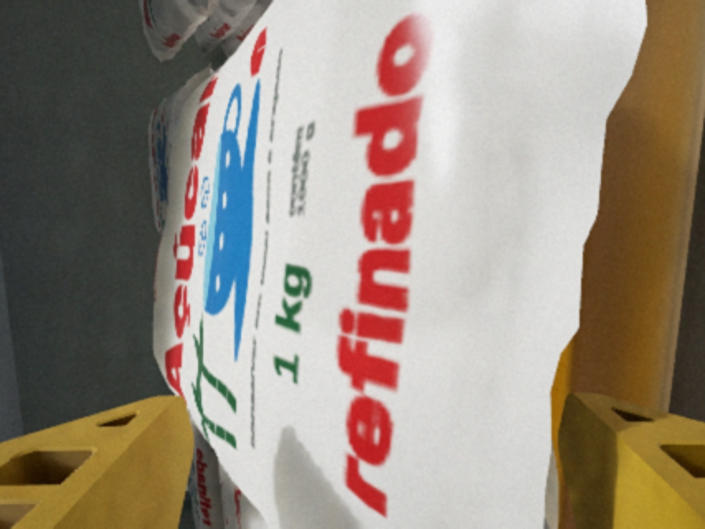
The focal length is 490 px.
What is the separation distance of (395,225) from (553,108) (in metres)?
0.027

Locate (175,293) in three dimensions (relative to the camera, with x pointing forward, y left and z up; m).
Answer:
(0.195, 0.069, -0.011)

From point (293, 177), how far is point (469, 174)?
43mm

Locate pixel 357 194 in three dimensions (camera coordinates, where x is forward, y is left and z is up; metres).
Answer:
(0.083, -0.001, 0.012)

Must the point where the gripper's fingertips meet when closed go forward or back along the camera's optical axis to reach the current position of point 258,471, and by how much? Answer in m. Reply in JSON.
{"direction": "forward", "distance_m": 0.020}

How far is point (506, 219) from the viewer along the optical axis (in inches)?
2.65

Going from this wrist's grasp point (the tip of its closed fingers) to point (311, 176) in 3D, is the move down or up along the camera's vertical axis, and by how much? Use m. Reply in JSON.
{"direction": "up", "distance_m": 0.045}

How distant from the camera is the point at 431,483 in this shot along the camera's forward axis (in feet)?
0.244

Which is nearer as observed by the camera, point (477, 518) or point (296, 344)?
point (477, 518)

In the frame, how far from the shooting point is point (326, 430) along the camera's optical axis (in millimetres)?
89

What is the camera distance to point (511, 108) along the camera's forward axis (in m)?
0.067

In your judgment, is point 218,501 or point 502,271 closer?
point 502,271

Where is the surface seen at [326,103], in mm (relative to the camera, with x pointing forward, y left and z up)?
(91, 5, 30)

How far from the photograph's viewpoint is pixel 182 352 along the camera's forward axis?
182 millimetres

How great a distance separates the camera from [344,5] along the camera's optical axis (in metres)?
0.086

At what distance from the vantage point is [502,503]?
2.74 inches

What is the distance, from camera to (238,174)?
13.2 centimetres

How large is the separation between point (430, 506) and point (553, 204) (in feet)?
0.158

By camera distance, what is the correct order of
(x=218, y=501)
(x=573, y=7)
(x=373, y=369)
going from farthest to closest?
1. (x=218, y=501)
2. (x=373, y=369)
3. (x=573, y=7)

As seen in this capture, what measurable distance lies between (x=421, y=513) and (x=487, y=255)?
0.041 metres

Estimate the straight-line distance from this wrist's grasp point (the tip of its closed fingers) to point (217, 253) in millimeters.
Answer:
75

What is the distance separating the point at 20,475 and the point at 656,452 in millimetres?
88

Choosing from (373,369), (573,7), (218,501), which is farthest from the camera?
(218,501)

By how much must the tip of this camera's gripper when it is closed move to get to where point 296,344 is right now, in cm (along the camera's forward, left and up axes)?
(0.5, 1.6, 1.2)

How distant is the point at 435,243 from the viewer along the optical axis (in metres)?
0.072

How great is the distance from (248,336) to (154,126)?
360mm

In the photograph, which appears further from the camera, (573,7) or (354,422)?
(354,422)
